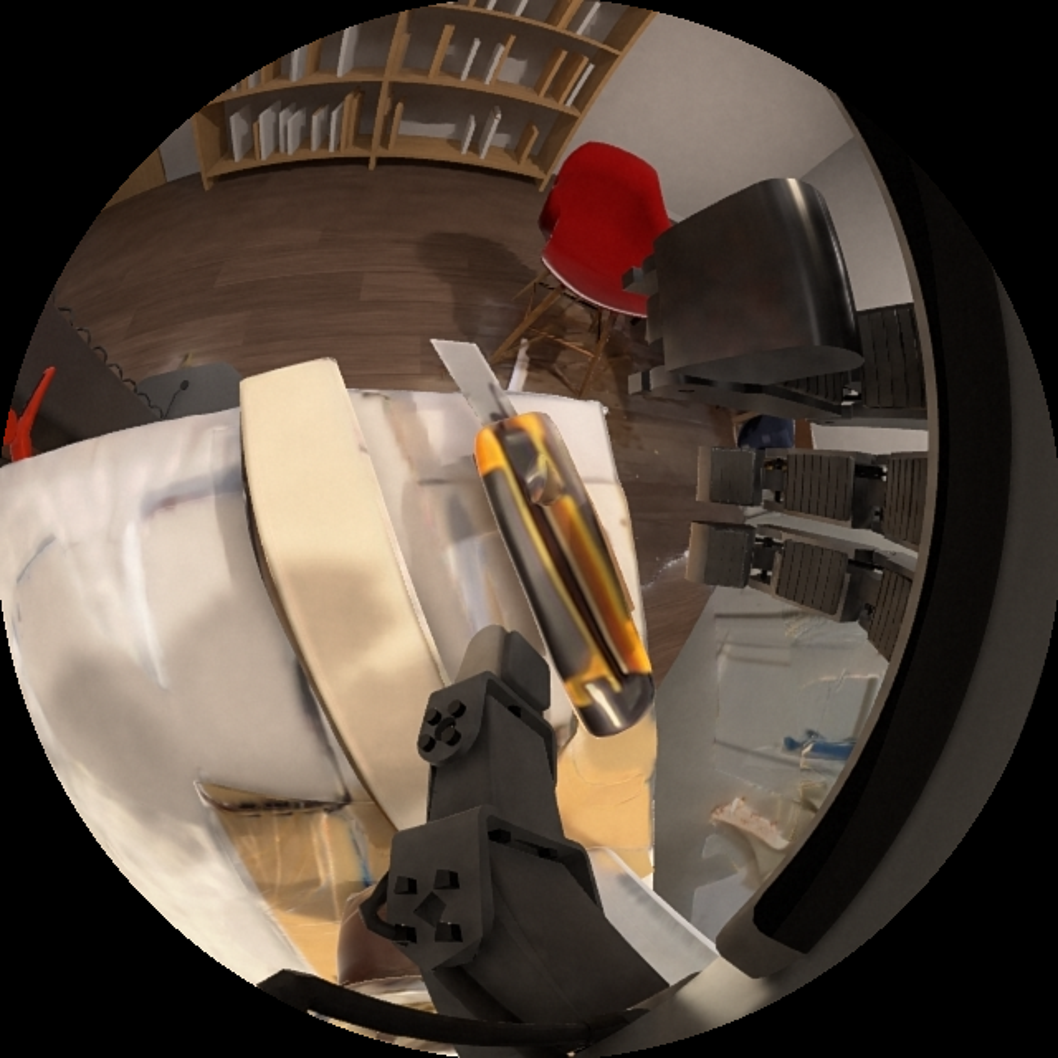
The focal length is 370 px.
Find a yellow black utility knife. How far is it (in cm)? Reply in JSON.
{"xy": [577, 609], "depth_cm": 15.0}
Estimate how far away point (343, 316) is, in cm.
113.8
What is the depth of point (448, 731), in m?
0.064
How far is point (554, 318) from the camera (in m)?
1.484
